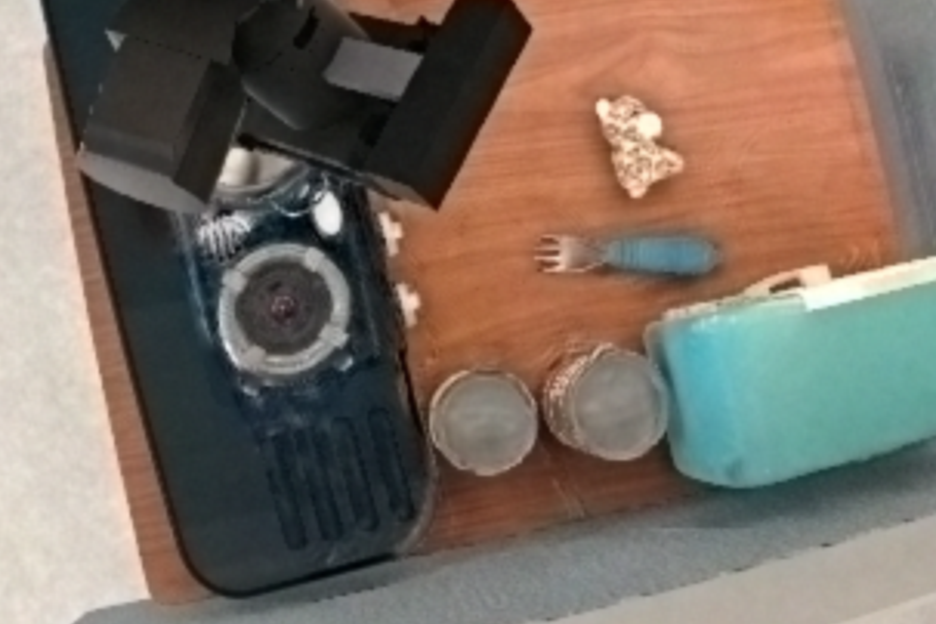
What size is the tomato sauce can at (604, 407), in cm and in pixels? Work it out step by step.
Actual size ≈ 6.5 cm
Edges: (589, 450), (626, 352)
Size in the image = √((626 − 589)² + (450 − 352)²) = 105 px
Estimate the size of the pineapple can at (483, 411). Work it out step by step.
Actual size ≈ 6.7 cm
Edges: (483, 367), (483, 475)
Size in the image = 475 − 367 = 108 px
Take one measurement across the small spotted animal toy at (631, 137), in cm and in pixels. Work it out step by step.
Actual size ≈ 5.9 cm
Edges: (611, 102), (655, 178)
Size in the image = √((655 − 611)² + (178 − 102)²) = 88 px
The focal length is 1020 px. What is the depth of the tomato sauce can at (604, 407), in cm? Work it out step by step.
Distance from the camera = focal length × actual size ÷ size in the image = 1020 × 6.5 ÷ 105 = 63.1 cm
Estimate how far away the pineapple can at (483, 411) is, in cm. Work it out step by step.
Distance from the camera = focal length × actual size ÷ size in the image = 1020 × 6.7 ÷ 108 = 63.3 cm
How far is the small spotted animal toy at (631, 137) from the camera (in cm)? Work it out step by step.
Distance from the camera = focal length × actual size ÷ size in the image = 1020 × 5.9 ÷ 88 = 68.4 cm
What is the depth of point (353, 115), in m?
0.449
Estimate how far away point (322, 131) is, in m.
0.456
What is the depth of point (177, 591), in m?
0.691
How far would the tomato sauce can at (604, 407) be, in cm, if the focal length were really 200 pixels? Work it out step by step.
Distance from the camera = focal length × actual size ÷ size in the image = 200 × 6.5 ÷ 105 = 12.4 cm
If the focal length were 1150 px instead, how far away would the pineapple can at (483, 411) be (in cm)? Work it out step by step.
Distance from the camera = focal length × actual size ÷ size in the image = 1150 × 6.7 ÷ 108 = 71.3 cm
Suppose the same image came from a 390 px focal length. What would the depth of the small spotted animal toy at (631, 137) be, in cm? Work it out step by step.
Distance from the camera = focal length × actual size ÷ size in the image = 390 × 5.9 ÷ 88 = 26.1 cm
